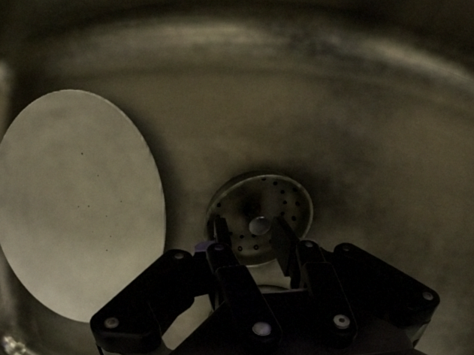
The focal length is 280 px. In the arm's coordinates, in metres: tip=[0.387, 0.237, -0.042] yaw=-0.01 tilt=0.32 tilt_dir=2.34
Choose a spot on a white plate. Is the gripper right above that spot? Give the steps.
White plate: at (66, 234)
Going straight down, the gripper lands at: (252, 227)
Gap right in the image ≈ -0.191 m
Gap up in the image ≈ -0.023 m
Image right, in the arm's axes = (cos(yaw), sin(yaw)) = (cos(-0.01), sin(-0.01)) = (1.000, -0.010)
Image up, in the arm's axes = (-sin(yaw), cos(yaw)) = (0.010, 1.000)
Move = gap right × image right + gap up × image up = -0.191 × (1.000, -0.010) + (-0.023) × (0.010, 1.000) = (-0.191, -0.021) m
New position = tip + move = (0.387, 0.237) + (-0.191, -0.021) = (0.196, 0.216) m
Length of the move = √((-0.191)² + (-0.021)²) = 0.192 m
Lined up (within 0.02 m)? 0.192 ≥ 0.02, so no
